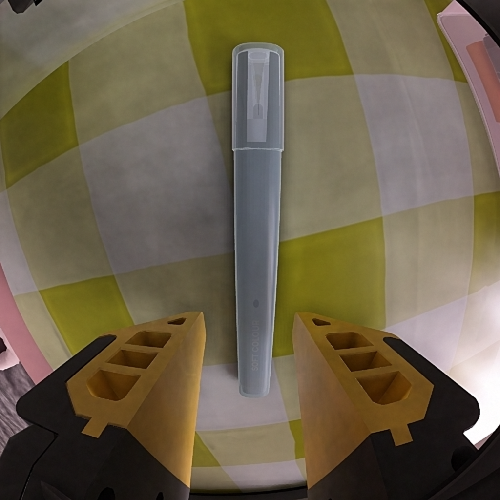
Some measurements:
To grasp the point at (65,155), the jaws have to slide left.
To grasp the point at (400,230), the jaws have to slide right.
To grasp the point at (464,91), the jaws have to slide right.
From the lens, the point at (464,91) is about 7 centimetres away.
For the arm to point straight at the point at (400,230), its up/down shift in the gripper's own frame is 3 centimetres up.
